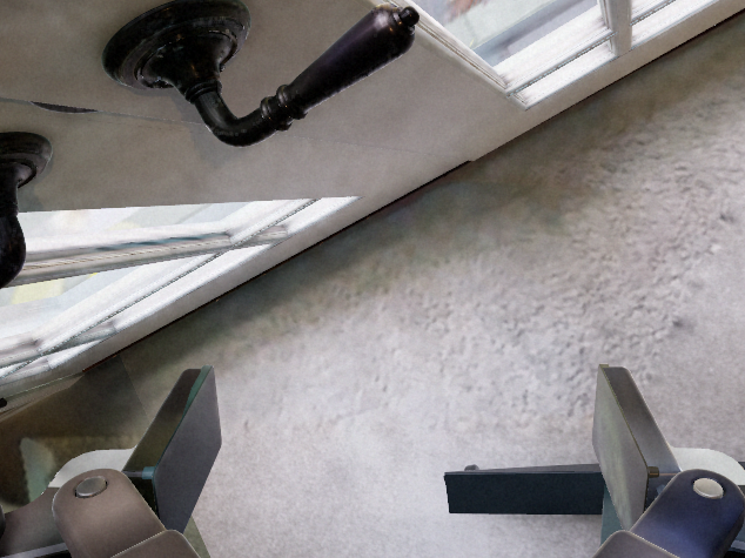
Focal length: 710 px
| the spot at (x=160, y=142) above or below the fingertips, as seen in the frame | above |
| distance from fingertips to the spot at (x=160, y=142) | 13.0 in |
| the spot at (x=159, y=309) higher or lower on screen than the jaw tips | higher |
